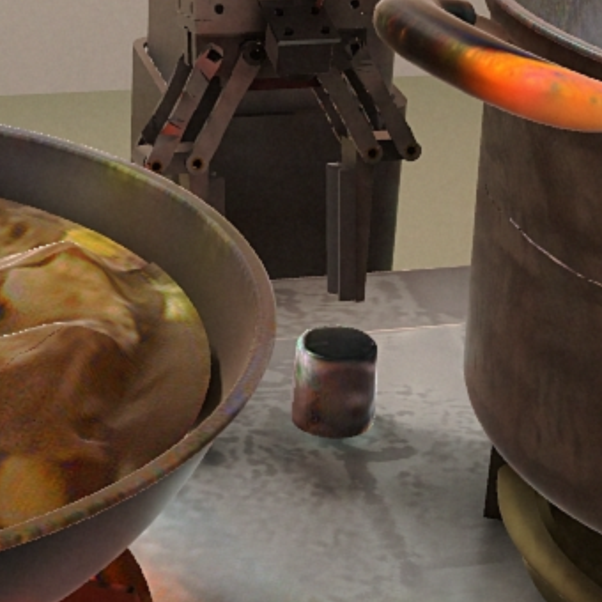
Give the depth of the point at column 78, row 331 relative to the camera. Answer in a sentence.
From the lens, the point at column 78, row 331 is about 65.4 cm away.
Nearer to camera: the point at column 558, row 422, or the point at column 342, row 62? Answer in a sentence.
Looking at the point at column 558, row 422 and the point at column 342, row 62, what sits nearer the lens is the point at column 558, row 422.
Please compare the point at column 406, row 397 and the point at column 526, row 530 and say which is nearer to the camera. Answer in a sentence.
From the camera's viewpoint, the closer of the point at column 406, row 397 and the point at column 526, row 530 is the point at column 526, row 530.
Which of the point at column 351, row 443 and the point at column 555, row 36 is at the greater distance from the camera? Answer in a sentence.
Between the point at column 351, row 443 and the point at column 555, row 36, the greater distance from the camera belongs to the point at column 351, row 443.
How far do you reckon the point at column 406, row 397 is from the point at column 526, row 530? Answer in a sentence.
Between the point at column 406, row 397 and the point at column 526, row 530, the distance is 16.2 cm.
